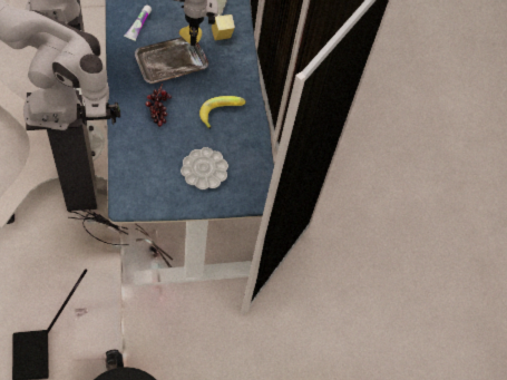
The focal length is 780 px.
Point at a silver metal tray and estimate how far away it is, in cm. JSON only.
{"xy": [159, 69], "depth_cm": 317.6}
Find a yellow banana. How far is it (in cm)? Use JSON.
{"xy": [203, 114], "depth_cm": 305.6}
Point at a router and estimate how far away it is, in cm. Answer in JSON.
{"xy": [23, 361], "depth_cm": 329.6}
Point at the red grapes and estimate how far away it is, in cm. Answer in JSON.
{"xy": [156, 99], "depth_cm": 306.1}
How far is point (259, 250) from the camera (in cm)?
285.4
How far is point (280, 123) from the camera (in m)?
3.693
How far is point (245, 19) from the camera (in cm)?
332.6
